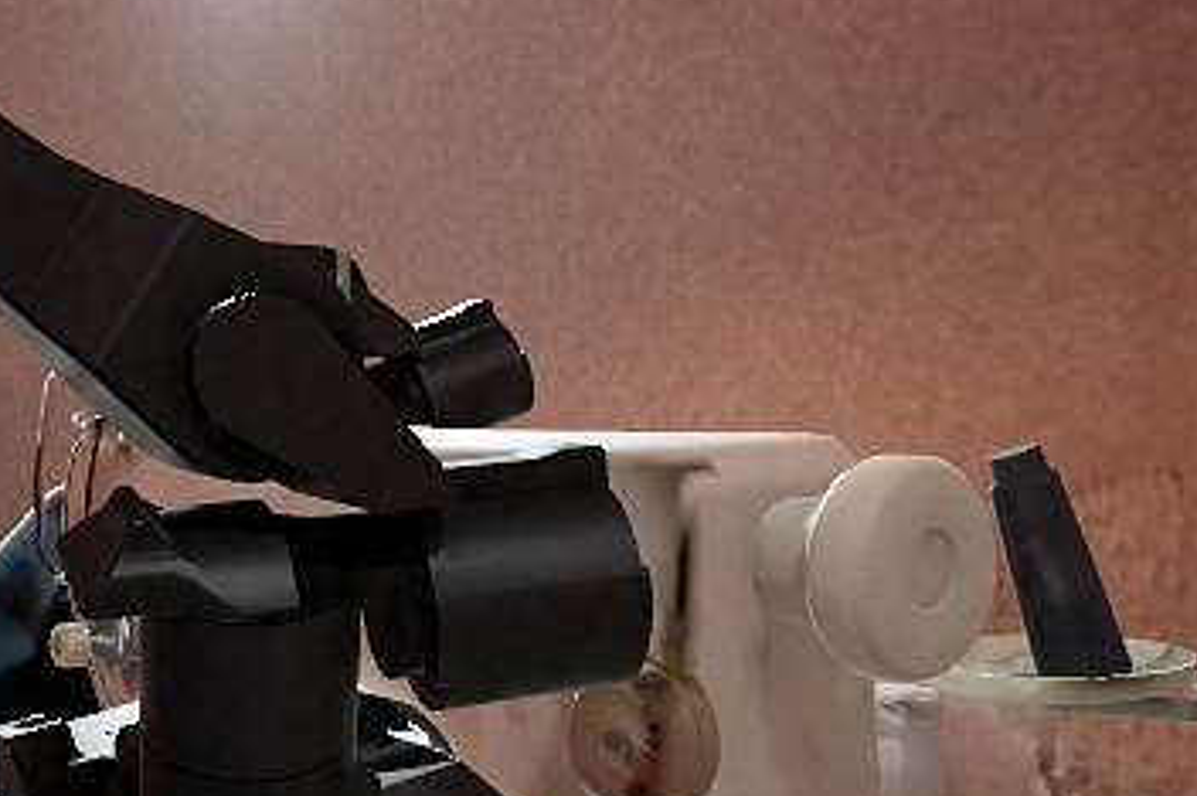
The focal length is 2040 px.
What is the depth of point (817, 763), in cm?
67.7
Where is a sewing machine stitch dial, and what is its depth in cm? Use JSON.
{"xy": [647, 767], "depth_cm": 62.2}
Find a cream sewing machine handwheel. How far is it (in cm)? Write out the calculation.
Pixel: (892, 539)
Opposite edges: (752, 569), (996, 569)
Size in the image = 996 − 752 = 244 px
Actual size ≈ 7.6 cm
Distance from the camera = focal length × actual size ÷ size in the image = 2040 × 7.6 ÷ 244 = 63.5 cm
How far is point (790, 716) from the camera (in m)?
0.668
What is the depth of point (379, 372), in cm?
107.7
